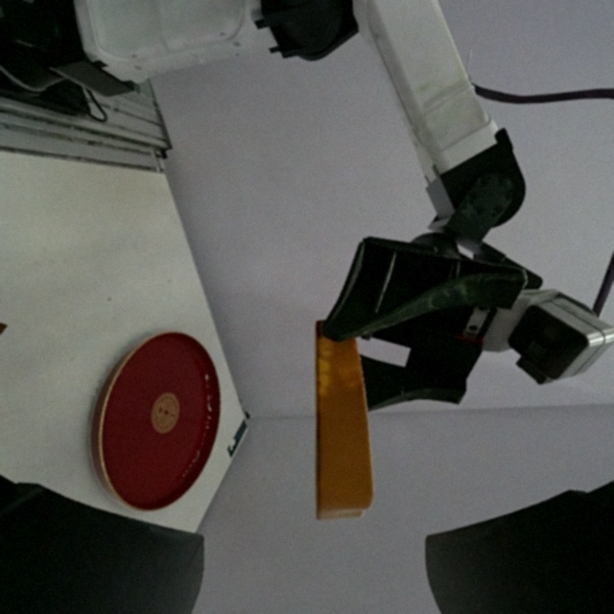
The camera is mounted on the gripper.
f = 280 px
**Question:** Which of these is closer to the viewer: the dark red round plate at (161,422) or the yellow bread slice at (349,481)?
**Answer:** yellow bread slice

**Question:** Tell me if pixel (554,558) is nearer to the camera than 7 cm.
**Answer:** Yes

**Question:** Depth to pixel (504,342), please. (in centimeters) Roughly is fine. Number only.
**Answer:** 22

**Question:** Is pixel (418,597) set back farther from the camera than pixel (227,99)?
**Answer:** No

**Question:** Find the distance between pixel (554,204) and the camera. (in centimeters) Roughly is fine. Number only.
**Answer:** 57

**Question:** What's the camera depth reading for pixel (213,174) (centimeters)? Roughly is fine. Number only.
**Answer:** 67

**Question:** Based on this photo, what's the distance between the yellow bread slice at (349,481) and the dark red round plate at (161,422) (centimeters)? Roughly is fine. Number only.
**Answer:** 52

